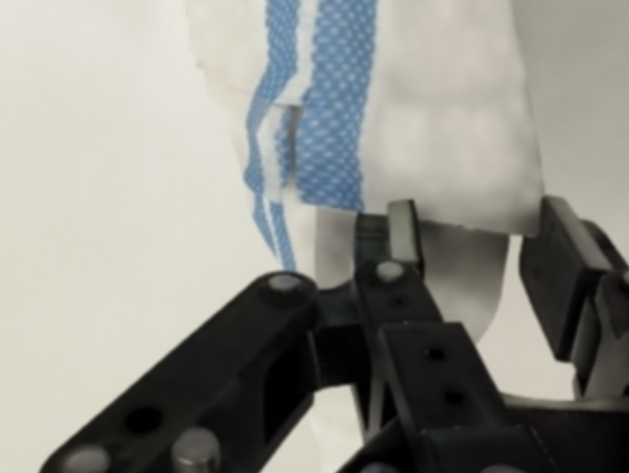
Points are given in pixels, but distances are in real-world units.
How much is the distance from point (169, 315) to point (236, 231)? Use a full sentence.
The direct distance between point (169, 315) and point (236, 231) works out to 9.0 cm.
depth of point (169, 315)
Use a full sentence.
The distance between the lens and point (169, 315) is 51.9 cm.
is point (366, 21) more distant from the lens than point (62, 231)
no
Which is more close to camera, point (528, 159) or point (220, 317)? Use a full sentence.
Of point (528, 159) and point (220, 317), the shallower in depth is point (220, 317).
which is deeper point (236, 231) or point (114, 461)
Use a full sentence.
Measured from the camera, the farther of point (236, 231) and point (114, 461) is point (236, 231).
Estimate the true distance between point (62, 231) and point (114, 461). Use a full sentence.
The Euclidean distance from point (62, 231) to point (114, 461) measures 43.7 cm.
